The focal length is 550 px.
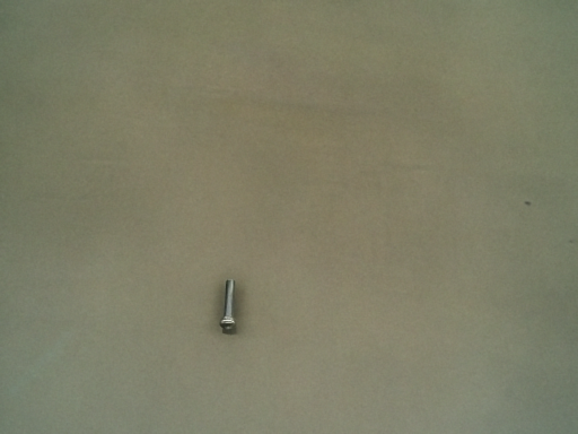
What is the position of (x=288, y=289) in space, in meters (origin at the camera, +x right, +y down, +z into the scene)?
(0.000, 0.042, 0.317)

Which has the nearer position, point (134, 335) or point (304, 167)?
point (134, 335)

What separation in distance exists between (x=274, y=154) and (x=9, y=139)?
18.5 cm

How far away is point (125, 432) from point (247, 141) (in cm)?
19.7

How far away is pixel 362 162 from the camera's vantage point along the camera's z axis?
1.204 feet

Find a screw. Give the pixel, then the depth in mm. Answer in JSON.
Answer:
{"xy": [230, 320], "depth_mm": 296}

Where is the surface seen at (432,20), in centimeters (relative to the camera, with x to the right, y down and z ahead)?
(11.7, -16.0, 44.7)

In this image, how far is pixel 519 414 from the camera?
0.28 meters

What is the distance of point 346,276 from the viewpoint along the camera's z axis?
0.32m

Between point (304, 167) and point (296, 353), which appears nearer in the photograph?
point (296, 353)

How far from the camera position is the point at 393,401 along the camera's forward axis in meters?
0.28

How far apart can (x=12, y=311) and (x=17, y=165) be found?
0.354ft

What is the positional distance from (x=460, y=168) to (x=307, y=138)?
10.4cm

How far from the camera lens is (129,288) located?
318 mm

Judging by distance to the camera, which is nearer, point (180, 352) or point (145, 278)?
point (180, 352)

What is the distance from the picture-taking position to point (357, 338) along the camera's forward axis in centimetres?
30.1

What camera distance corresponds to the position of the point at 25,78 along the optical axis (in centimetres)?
41.4

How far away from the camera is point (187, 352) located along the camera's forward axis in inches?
11.71
